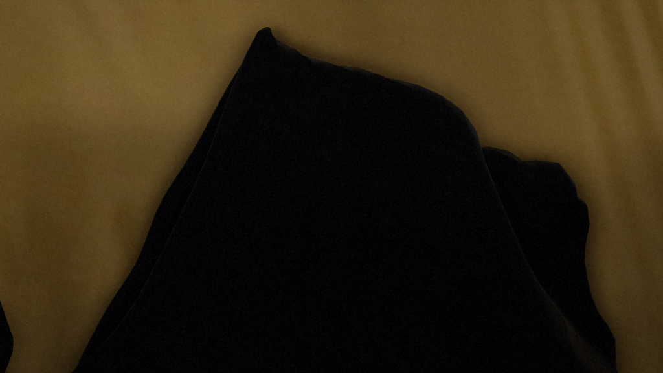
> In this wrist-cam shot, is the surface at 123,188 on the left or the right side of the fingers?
Confirmed: left.
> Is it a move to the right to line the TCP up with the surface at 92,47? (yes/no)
no
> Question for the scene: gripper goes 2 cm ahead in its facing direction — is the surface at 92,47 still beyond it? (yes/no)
yes
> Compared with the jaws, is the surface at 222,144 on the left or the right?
Left.
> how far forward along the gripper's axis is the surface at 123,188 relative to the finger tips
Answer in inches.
Still 1.3 in.
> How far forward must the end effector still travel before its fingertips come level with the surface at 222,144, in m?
It's 0.027 m.
